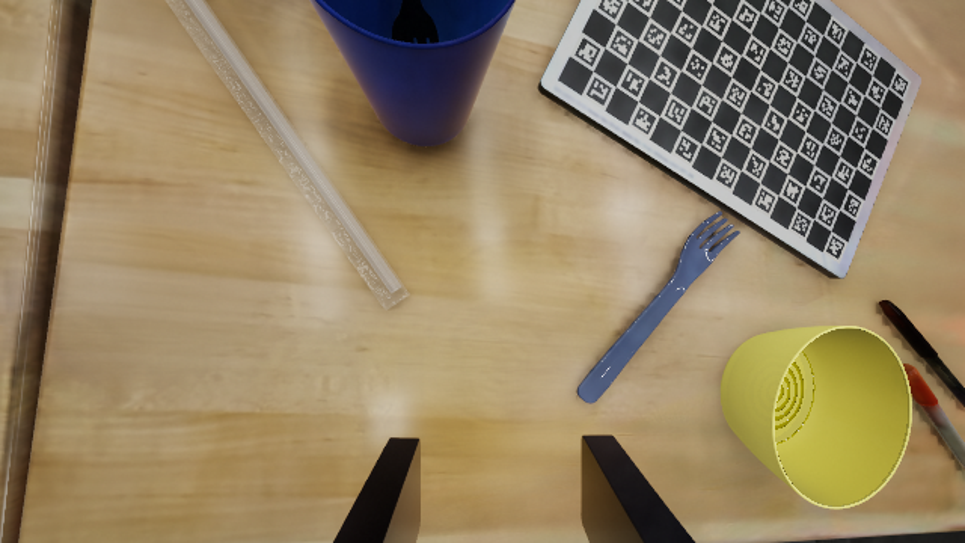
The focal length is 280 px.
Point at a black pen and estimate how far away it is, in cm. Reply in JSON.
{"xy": [947, 377], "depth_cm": 25.8}
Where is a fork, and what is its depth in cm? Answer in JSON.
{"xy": [602, 376], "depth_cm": 20.4}
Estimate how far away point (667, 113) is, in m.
0.211
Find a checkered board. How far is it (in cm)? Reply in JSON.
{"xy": [821, 86], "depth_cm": 23.4}
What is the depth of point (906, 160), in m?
0.260
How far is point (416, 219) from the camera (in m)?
0.187
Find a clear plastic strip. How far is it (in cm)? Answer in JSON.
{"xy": [355, 242], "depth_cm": 17.4}
